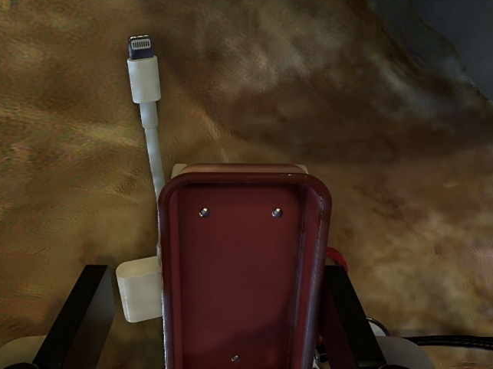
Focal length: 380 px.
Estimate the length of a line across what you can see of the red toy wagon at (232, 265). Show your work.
True size ~ 5.0 cm
Opposite edges: (160, 265), (324, 265)
Size in the image = 324 - 160 = 164 px
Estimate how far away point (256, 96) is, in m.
0.130
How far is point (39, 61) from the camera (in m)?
0.105
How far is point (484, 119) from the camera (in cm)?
11.1
